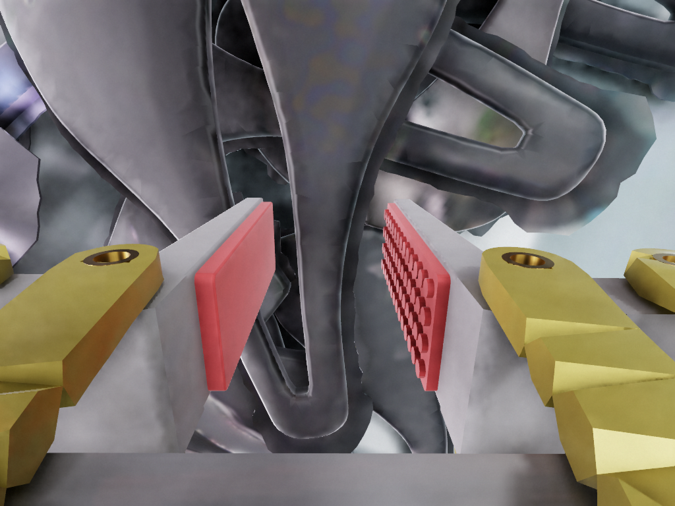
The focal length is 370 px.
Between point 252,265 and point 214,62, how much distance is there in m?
0.098

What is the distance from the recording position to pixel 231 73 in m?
0.138

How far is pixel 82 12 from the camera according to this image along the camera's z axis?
0.352ft

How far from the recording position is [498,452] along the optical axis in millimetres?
50

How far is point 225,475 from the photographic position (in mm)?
23

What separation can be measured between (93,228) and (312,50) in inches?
5.96

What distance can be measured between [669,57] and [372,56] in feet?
0.463

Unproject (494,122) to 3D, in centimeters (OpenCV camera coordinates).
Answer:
(6.6, -5.5, 15.5)

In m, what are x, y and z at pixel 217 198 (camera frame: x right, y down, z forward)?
(-0.037, -0.017, 0.115)

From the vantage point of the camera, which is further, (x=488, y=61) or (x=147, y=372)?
(x=488, y=61)

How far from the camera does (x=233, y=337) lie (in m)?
0.066

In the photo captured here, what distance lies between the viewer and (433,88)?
0.148m

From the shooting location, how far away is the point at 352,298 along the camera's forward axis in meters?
0.135

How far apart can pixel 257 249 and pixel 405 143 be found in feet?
0.222

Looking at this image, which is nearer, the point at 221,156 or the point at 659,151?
the point at 221,156

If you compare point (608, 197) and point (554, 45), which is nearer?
point (608, 197)

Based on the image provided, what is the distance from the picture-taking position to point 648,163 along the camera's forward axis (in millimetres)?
184
